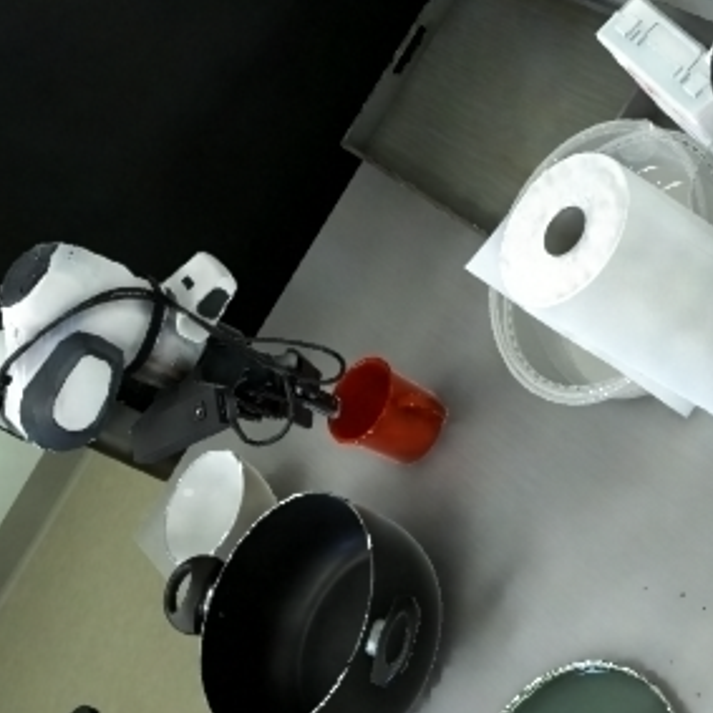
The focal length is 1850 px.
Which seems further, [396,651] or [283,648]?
[283,648]

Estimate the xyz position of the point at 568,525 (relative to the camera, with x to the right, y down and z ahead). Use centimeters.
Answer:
(18.9, 15.1, 164.6)

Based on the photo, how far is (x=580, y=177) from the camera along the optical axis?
4.515ft

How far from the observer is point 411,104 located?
2.081 m

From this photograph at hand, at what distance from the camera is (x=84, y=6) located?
1980 mm

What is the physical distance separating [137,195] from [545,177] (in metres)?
0.788

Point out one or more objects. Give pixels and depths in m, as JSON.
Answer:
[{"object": "black pot", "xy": [346, 633], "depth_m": 1.811}, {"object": "red cup", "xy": [366, 391], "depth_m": 1.862}, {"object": "white paper towel roll", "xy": [653, 306], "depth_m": 1.358}]

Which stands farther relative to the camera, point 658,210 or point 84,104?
point 84,104

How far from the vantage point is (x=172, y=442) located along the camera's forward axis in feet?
5.558

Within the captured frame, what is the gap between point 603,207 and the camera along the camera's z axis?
134.4 centimetres

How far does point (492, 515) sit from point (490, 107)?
1.580 feet

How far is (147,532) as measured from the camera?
2153 mm

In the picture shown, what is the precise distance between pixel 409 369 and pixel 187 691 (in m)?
1.803

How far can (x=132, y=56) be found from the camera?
6.646 ft

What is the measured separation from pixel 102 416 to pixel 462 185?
51.2 cm

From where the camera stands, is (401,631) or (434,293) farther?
(434,293)

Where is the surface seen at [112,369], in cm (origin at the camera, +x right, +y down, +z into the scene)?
(-21.6, 1.1, 164.6)

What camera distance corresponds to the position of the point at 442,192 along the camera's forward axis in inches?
77.70
